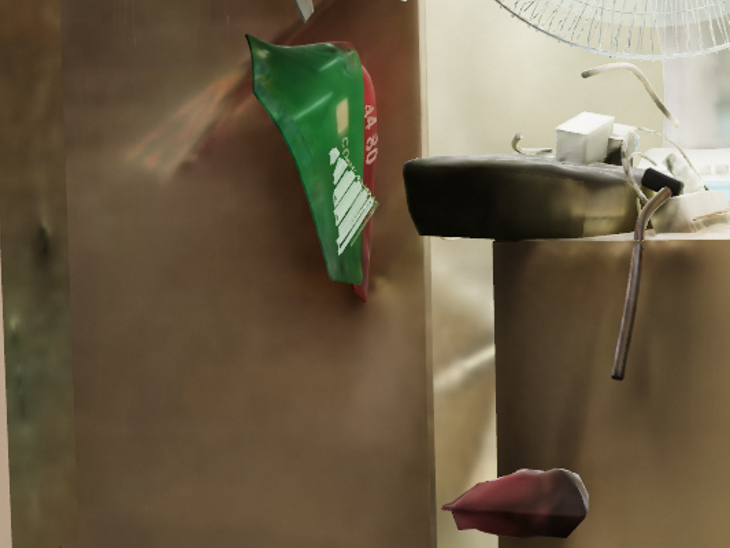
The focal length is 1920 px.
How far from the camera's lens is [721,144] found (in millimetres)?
1840

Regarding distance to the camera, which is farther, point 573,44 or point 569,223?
point 573,44

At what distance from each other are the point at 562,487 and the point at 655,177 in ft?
0.909

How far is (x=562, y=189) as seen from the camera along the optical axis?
4.797ft

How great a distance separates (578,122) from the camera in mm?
1613

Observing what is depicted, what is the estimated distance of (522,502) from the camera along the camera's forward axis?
139.3 centimetres

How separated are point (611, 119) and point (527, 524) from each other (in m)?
0.399

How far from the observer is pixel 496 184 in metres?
1.477

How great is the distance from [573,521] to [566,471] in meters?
0.045

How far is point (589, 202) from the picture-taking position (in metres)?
1.472

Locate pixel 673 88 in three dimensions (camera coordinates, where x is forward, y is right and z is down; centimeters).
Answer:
(186.5, 30.0, -18.1)

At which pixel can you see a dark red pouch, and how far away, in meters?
(559,503), 1.383 meters

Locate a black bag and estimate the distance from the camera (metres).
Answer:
[541, 208], 1.469 metres

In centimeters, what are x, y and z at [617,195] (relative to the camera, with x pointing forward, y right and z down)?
(149.6, 19.7, -6.2)

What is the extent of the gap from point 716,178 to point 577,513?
0.439 metres

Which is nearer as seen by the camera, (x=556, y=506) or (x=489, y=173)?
(x=556, y=506)

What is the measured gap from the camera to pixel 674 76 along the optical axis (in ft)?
6.113

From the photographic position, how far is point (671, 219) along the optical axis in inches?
59.14

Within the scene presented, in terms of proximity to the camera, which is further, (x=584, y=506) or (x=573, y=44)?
(x=573, y=44)
